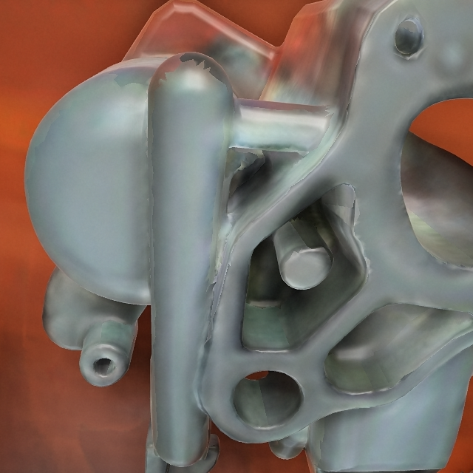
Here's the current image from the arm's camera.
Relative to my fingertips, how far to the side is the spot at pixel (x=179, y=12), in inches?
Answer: 0.2 in to the left.
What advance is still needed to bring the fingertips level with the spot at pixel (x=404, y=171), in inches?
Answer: Approximately 0.4 in.
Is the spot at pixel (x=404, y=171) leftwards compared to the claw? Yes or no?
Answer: No.
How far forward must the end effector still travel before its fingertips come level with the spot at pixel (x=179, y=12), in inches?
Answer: Approximately 0.7 in.
